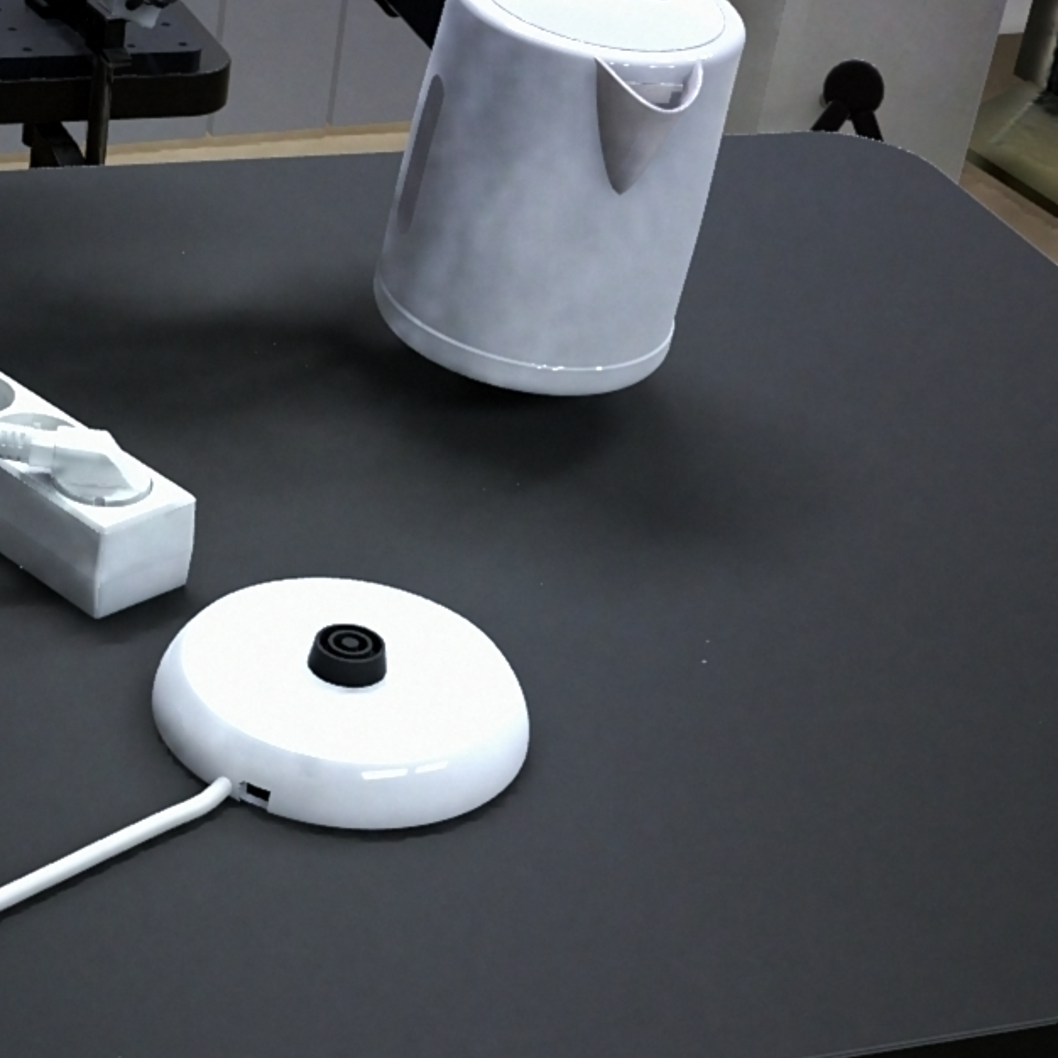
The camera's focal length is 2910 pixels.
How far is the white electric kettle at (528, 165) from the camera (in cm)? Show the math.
Physical span ≈ 12.8 cm
Opposite edges: (409, 135), (704, 209)
Apparent span = √((704 − 409)² + (209 − 135)²) = 304 px
Depth = focal length × physical span / apparent span = 2910 × 12.8 / 304 = 122.5 cm
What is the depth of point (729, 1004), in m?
0.95
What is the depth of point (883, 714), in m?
1.11
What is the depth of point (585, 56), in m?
1.16
